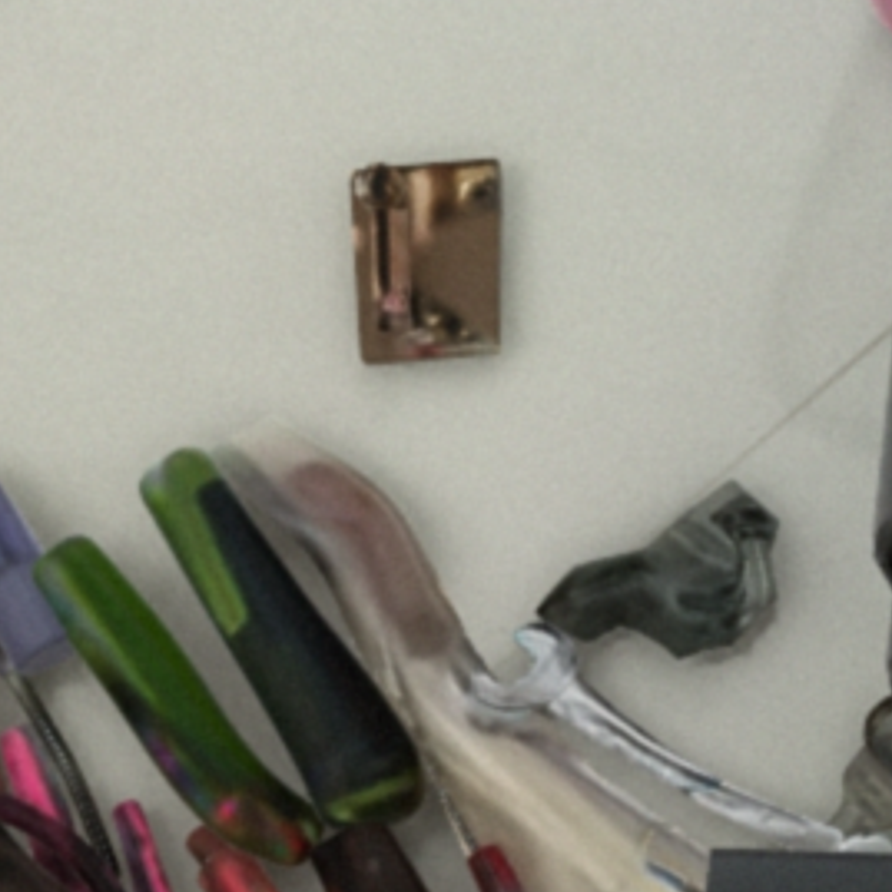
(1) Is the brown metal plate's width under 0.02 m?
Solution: Nope.
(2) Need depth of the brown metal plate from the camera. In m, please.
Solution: 1.27
